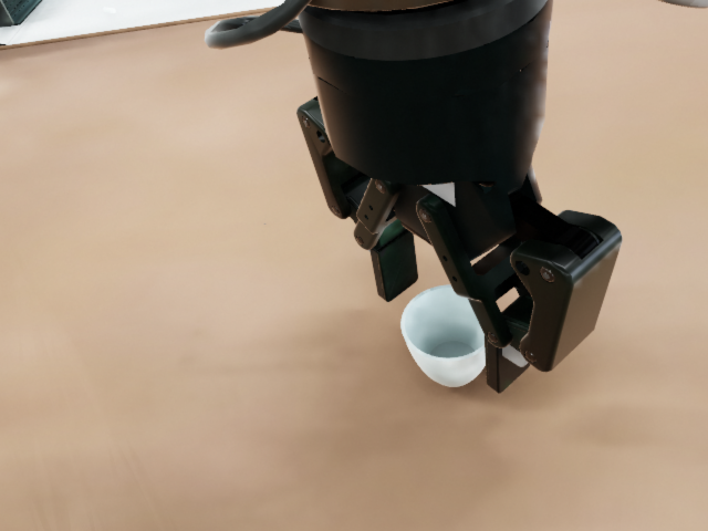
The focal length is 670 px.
Distance of the point at 217,86 relative to the point at 30,394? (in centimeters) Digits only.
30.7
I want to know how far the point at 427,420 is from the point at 699,394. (in centimeters) Digits only.
12.7
Looking at this photo, what's the depth of the point at 254,392? (in centimeters) Digits only.
35.7
the depth at the point at 699,394? (in centimeters) Digits only.
31.5
Is the point at 218,122 further away from the camera than the point at 427,420? Write 1 for yes and 0 for no.
1
